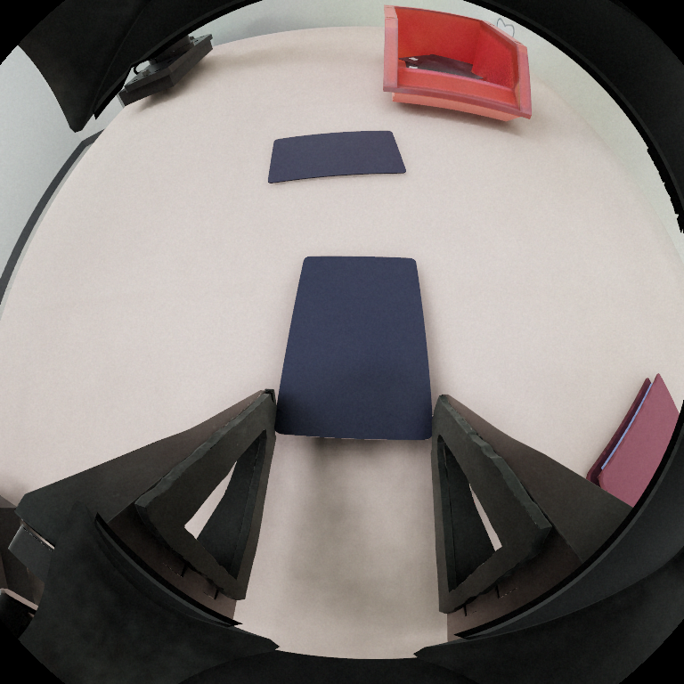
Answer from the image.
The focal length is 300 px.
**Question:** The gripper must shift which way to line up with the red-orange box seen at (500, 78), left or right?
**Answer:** Right.

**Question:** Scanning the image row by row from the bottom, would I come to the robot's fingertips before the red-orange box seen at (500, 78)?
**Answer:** Yes.

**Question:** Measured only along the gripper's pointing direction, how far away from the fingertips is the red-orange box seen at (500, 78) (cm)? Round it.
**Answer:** 22 cm.

